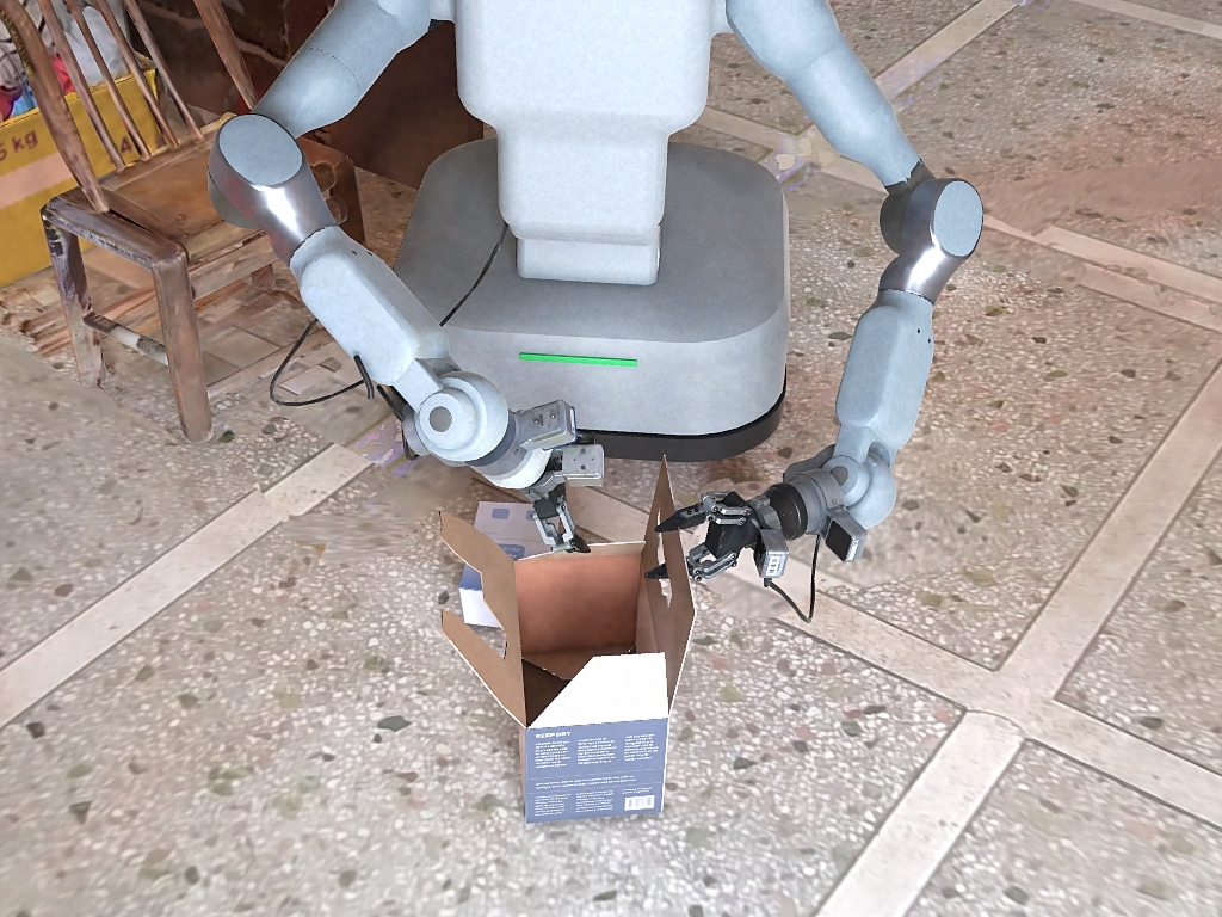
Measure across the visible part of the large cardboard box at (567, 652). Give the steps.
Physical size: about 23.7 cm
Opposite edges: (473, 671), (693, 627)
Size in pixels = sqrt((693 - 473)^2 + (671 - 627)^2) = 224 px
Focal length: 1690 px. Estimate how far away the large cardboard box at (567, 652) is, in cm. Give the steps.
Distance from the camera = focal length * physical size / size in pixels = 1690 * 23.7 / 224 = 178.8 cm
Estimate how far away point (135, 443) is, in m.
2.469
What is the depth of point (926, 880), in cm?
187.5
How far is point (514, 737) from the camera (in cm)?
202.9
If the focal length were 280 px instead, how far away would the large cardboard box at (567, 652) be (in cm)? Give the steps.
Distance from the camera = focal length * physical size / size in pixels = 280 * 23.7 / 224 = 29.6 cm
